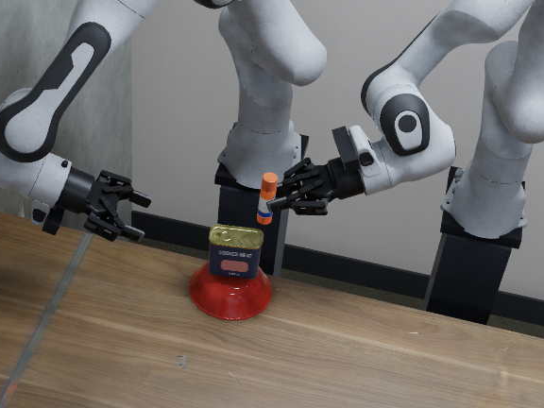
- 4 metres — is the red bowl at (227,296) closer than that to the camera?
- Yes
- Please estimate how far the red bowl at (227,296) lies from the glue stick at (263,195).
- 0.24 metres
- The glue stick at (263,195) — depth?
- 1.85 metres
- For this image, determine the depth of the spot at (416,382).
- 1.92 metres
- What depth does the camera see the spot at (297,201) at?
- 1.84 metres
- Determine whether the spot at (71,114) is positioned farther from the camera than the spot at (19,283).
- Yes
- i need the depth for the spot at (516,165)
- 2.09 metres
